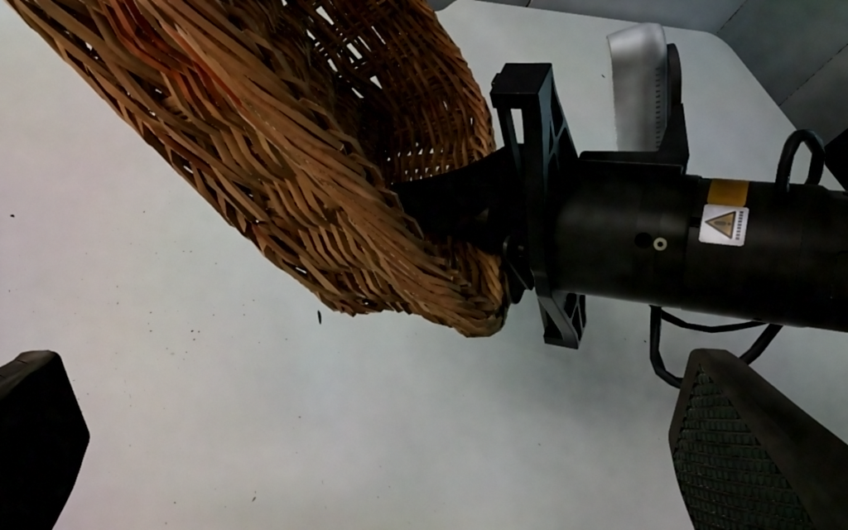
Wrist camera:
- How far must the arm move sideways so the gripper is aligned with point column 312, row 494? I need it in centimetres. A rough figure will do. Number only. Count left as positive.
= 5
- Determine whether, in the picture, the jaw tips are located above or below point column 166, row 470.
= Above
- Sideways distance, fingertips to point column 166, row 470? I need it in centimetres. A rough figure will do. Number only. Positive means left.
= 13
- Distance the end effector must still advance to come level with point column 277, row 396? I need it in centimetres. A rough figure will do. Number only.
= 21
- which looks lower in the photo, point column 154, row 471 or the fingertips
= Point column 154, row 471
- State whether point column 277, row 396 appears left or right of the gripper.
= left
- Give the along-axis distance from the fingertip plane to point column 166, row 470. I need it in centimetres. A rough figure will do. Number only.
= 15
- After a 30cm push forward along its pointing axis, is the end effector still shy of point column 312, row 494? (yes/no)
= No
